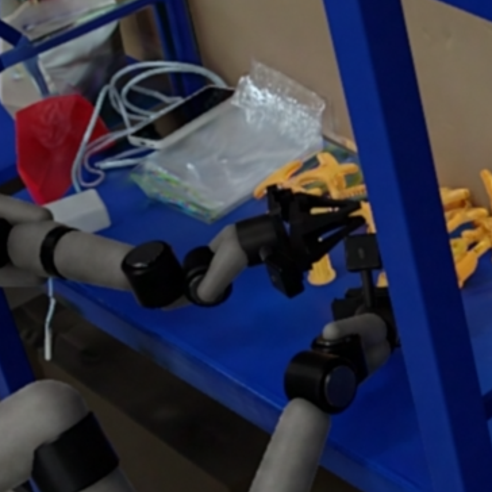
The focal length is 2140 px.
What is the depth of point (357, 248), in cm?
242.0
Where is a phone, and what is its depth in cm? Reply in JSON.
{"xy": [203, 108], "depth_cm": 300.5}
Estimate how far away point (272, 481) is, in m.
2.285
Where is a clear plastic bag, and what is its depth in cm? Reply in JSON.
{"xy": [206, 184], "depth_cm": 286.0}
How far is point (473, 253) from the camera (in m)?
2.610
